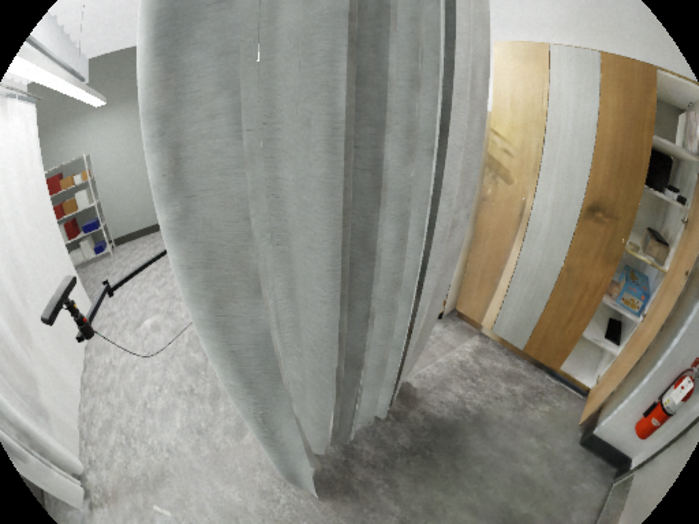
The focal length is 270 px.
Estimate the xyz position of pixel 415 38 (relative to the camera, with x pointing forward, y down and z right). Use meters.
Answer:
(0.422, -0.470, 0.139)

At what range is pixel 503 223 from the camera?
1.55 metres

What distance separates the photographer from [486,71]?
743mm

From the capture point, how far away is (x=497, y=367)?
1683 mm

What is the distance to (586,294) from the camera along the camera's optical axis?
1175 millimetres

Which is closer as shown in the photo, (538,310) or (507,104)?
(507,104)

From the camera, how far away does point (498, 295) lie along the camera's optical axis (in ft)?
5.68

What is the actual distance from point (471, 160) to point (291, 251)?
75.4 centimetres

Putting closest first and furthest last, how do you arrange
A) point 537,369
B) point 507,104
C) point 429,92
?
1. point 429,92
2. point 507,104
3. point 537,369

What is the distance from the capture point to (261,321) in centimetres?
39.3

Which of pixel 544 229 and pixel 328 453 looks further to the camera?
pixel 544 229

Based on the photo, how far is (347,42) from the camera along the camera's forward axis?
0.978ft

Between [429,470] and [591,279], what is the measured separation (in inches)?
55.79

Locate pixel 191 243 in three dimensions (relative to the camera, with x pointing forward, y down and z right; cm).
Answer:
(32.7, -2.5, -21.6)

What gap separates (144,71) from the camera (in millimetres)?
210

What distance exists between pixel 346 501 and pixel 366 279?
1.22 m

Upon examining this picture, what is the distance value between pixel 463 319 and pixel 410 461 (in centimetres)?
131.0
